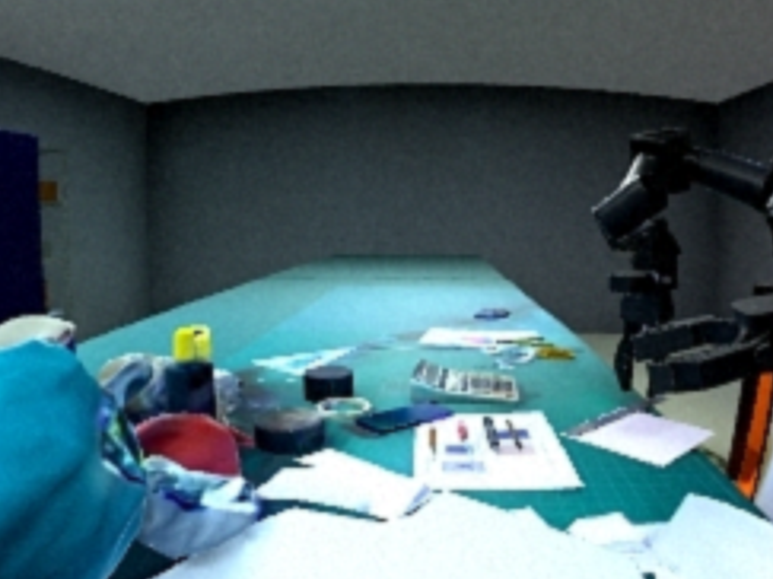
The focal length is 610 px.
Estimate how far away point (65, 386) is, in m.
0.475
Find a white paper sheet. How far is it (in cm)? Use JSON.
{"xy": [631, 431], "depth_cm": 90.9}
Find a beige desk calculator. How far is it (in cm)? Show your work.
Location: (504, 389)
Endpoints: (410, 379), (518, 392)
Size in the image = sqrt((518 - 410)^2 + (392 - 379)^2) = 109 px
Physical size ≈ 19.5 cm
Depth = focal length * physical size / size in the image = 610 * 19.5 / 109 = 109.1 cm
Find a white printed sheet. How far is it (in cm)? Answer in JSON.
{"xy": [453, 475], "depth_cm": 76.6}
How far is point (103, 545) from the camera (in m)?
0.444
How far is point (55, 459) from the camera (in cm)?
42.5
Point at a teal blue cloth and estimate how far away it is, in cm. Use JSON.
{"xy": [4, 497], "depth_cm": 37.5}
